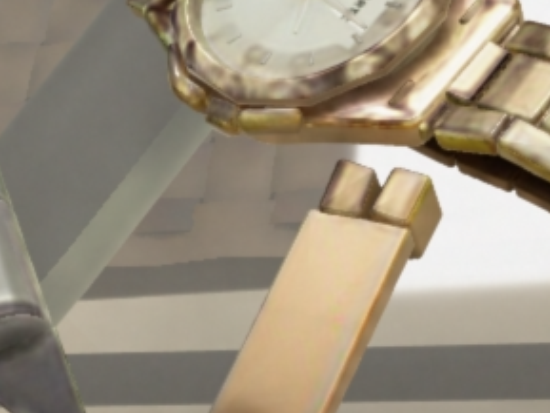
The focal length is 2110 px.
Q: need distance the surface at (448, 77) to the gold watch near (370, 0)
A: 17 mm
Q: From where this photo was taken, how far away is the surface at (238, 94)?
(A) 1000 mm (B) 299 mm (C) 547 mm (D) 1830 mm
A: B
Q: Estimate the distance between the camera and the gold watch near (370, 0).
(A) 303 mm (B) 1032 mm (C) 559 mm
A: A
